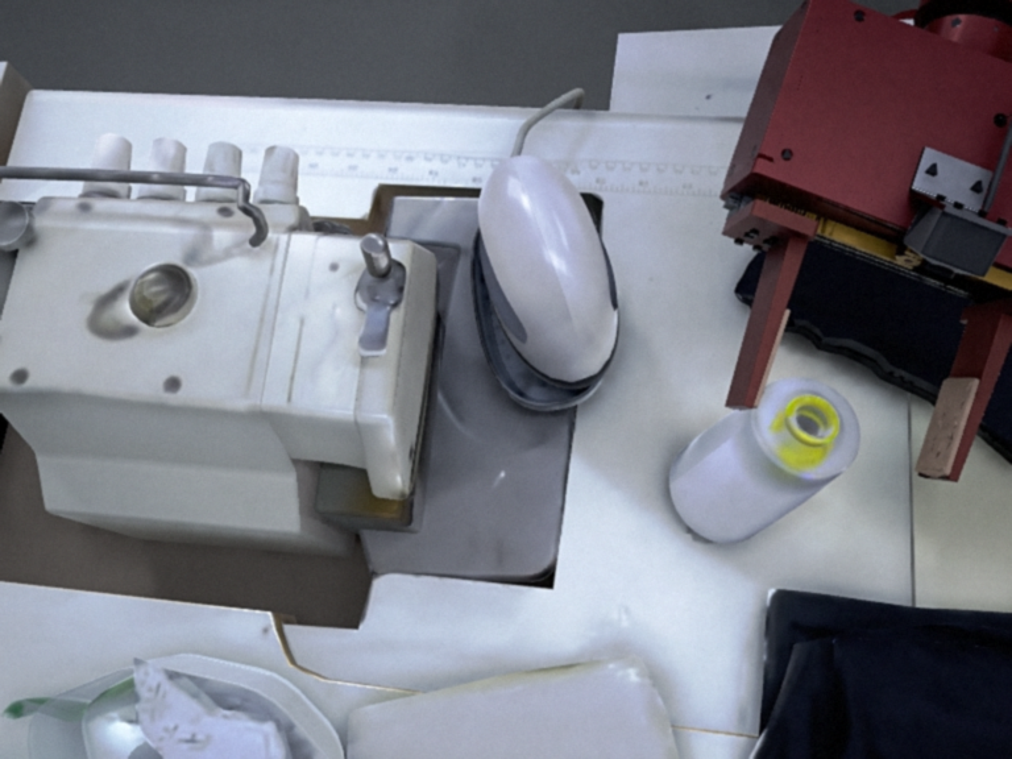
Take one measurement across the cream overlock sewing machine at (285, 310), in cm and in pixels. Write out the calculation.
True size ≈ 20.7 cm
Edges: (269, 550), (297, 152)
Size in the image = √((297 - 269)² + (550 - 152)²) = 399 px
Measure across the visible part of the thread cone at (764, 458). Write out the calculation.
True size ≈ 5.1 cm
Edges: (730, 413), (799, 505)
Size in the image = √((799 - 730)² + (505 - 413)²) = 115 px
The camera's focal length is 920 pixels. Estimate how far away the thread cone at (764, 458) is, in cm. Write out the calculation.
Depth = focal length · true size / size in the image = 920 · 5.1 / 115 = 40.8 cm
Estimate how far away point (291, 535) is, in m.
0.462
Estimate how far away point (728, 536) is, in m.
0.457
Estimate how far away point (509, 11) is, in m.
1.529
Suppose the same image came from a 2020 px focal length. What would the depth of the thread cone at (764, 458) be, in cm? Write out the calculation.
Depth = focal length · true size / size in the image = 2020 · 5.1 / 115 = 89.6 cm
